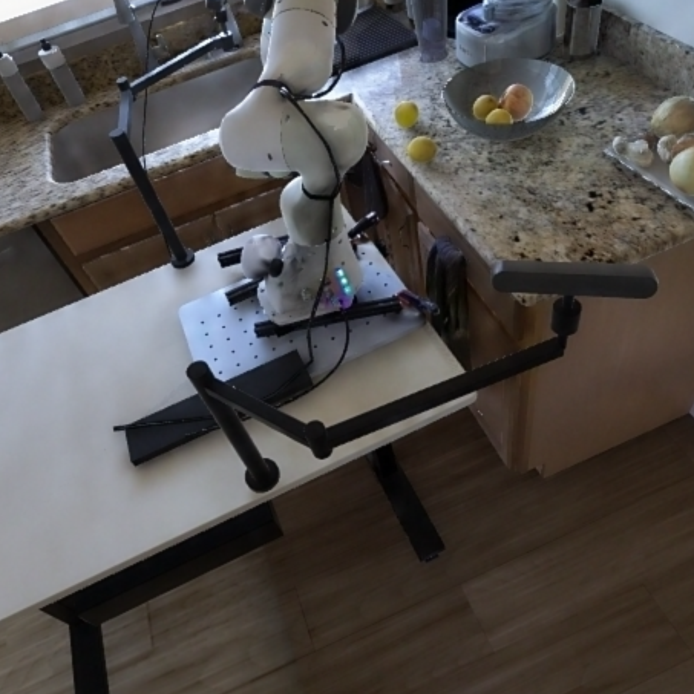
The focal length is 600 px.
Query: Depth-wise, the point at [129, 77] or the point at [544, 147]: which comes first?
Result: The point at [544, 147].
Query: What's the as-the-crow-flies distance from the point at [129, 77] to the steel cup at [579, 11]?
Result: 1.4 m.
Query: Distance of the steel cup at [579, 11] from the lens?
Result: 1.5 m.
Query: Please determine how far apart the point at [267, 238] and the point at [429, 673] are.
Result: 1.2 m.
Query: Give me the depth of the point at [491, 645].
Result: 1.6 m.
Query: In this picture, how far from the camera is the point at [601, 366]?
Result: 1.5 m.
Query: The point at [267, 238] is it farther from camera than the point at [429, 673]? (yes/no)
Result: No.
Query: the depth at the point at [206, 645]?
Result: 1.7 m.
